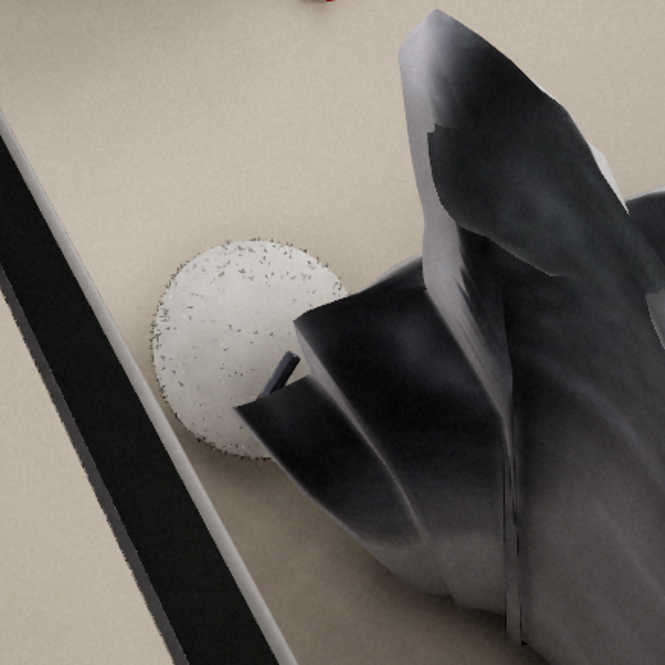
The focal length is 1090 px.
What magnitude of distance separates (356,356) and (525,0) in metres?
0.18

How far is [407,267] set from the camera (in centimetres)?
12.1

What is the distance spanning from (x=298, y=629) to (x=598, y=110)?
139mm

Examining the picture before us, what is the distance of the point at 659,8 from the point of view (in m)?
0.27

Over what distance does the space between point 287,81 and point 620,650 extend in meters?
0.16

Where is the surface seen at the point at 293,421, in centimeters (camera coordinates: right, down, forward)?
(-0.5, 1.2, 14.2)

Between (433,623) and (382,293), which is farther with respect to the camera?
(433,623)

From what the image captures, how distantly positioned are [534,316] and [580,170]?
21 mm

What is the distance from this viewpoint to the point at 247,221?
0.777 feet

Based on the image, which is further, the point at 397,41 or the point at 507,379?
the point at 397,41

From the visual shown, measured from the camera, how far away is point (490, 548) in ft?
0.52

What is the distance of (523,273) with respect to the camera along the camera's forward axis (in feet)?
0.30

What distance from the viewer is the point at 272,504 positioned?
201 millimetres

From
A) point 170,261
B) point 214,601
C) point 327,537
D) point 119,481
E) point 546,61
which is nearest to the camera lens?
point 327,537

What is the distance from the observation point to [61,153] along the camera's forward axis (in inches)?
9.76

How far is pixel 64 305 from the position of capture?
116.3cm

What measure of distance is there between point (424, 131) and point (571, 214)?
0.045 ft

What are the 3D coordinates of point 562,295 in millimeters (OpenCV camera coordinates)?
(19, -3, 90)

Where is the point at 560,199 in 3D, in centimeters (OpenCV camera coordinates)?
(1.7, -1.0, 8.1)

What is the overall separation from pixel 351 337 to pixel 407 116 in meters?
0.04

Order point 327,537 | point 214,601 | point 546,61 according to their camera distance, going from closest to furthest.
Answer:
point 327,537 < point 546,61 < point 214,601

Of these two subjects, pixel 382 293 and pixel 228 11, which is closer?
pixel 382 293

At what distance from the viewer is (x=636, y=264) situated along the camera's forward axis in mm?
77
